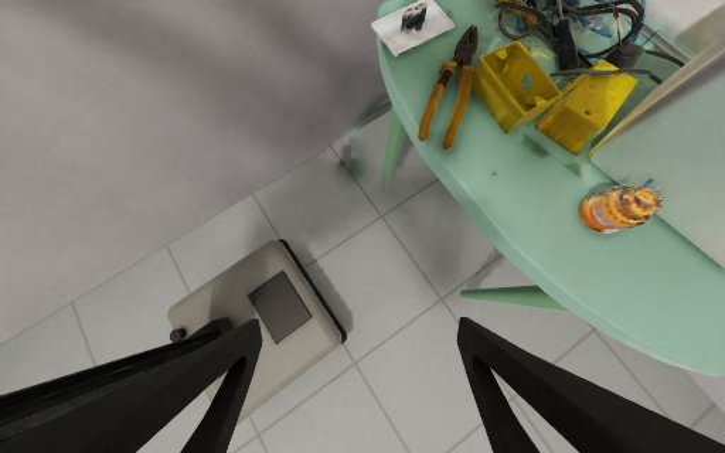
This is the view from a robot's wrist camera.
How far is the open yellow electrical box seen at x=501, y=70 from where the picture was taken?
~37.5 centimetres

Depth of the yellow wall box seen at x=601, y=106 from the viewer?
~31.1 centimetres

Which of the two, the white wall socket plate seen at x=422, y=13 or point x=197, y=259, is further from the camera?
point x=197, y=259

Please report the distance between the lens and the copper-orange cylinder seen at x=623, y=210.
~28.0 centimetres

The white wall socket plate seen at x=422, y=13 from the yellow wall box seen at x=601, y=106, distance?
~29.2 centimetres

